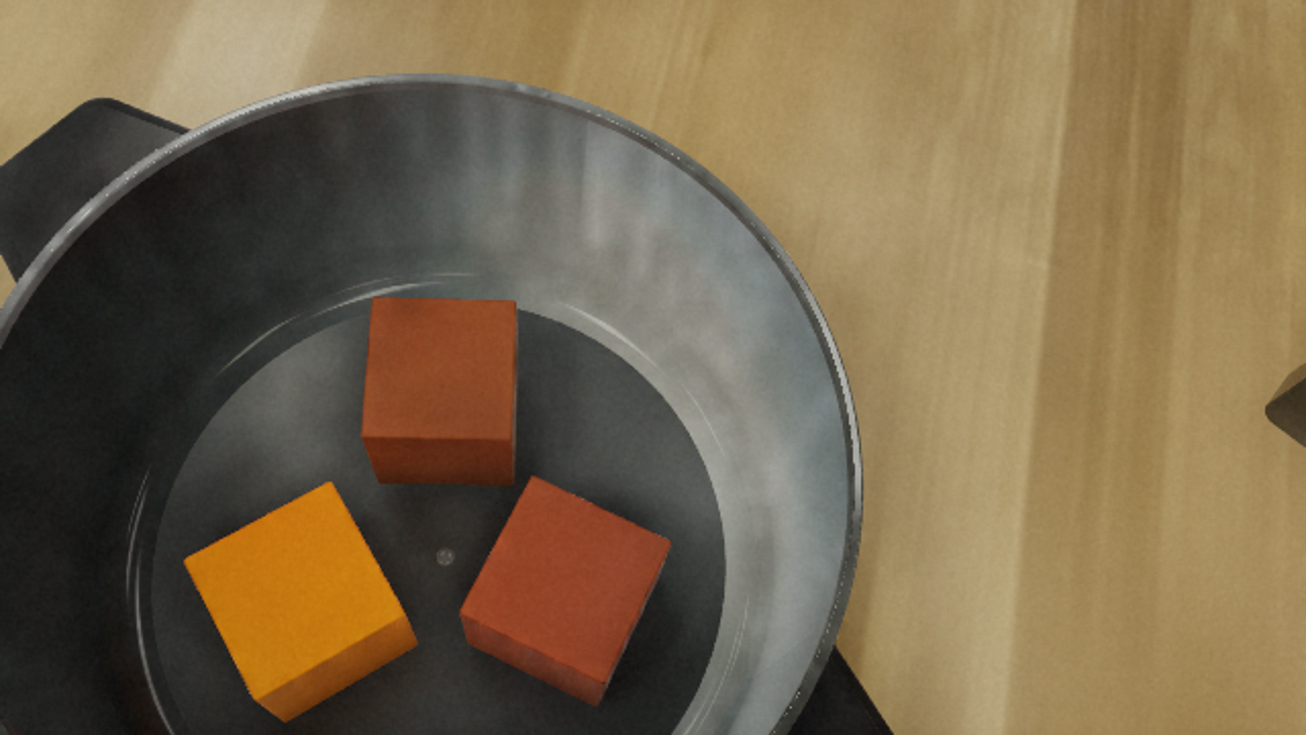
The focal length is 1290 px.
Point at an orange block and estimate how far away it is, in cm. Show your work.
Location: (323, 601)
Edges: (226, 645), (377, 564)
Size in the image = √((377 - 226)² + (645 - 564)²) = 171 px
Physical size ≈ 2.5 cm
Distance = focal length × physical size / size in the image = 1290 × 2.5 / 171 = 18.9 cm
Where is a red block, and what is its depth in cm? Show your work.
Location: (433, 356)
Edges: (437, 483), (442, 298)
Size in the image = √((442 - 437)² + (483 - 298)²) = 185 px
Physical size ≈ 3.4 cm
Distance = focal length × physical size / size in the image = 1290 × 3.4 / 185 = 23.7 cm
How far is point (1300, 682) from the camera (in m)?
0.238
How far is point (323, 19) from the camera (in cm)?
27.6
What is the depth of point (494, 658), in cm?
22.4
